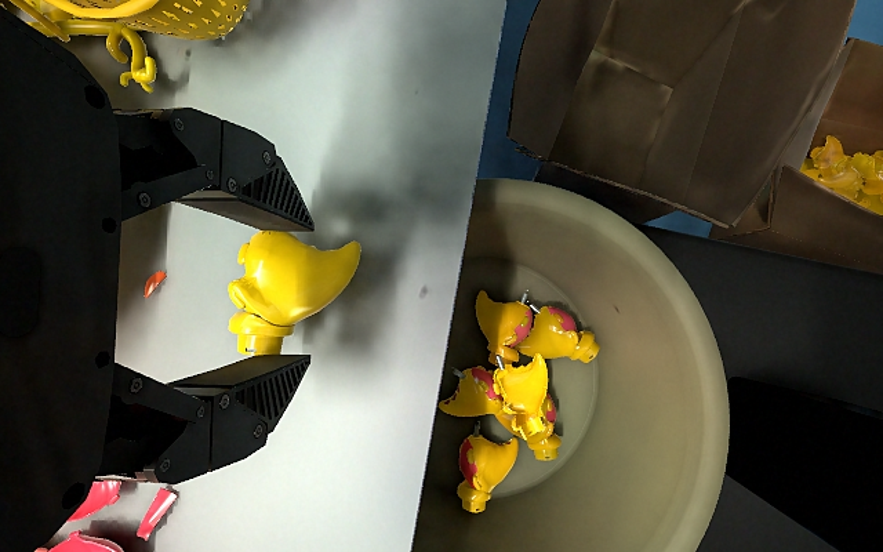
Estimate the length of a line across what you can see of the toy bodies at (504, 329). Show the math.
Actual size: about 6.0 cm
Edges: (504, 303), (504, 363)
Size in the image = 363 - 303 = 60 px
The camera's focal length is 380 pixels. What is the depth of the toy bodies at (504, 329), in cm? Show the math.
Distance = focal length * actual size / size in the image = 380 * 6.0 / 60 = 38.0 cm
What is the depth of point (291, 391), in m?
0.176
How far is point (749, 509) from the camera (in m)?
0.596
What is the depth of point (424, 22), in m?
0.232
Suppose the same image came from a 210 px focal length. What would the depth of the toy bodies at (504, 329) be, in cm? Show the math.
Distance = focal length * actual size / size in the image = 210 * 6.0 / 60 = 21.0 cm
